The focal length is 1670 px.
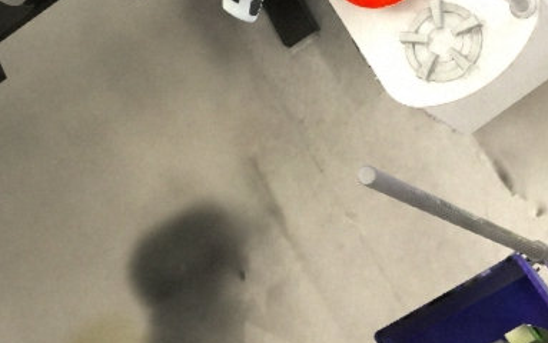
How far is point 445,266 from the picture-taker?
3144 millimetres

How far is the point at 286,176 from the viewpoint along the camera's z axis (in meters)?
3.308

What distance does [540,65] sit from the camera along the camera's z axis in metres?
2.963

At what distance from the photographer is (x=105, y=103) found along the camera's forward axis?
3507mm

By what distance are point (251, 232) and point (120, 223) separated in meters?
0.298

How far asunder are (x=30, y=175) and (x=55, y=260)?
0.651 feet

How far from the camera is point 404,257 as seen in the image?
3.180 m

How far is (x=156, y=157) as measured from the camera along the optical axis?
343.5cm

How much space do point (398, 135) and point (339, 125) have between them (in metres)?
0.126

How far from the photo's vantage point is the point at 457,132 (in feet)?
9.989

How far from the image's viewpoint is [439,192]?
10.406 feet

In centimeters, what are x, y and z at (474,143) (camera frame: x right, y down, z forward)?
(38.0, -5.3, 315.9)

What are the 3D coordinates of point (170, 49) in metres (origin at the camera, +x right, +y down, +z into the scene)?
(-0.215, -0.255, 3.462)

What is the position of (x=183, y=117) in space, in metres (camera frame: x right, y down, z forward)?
(-0.186, -0.110, 3.424)

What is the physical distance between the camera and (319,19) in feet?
10.934
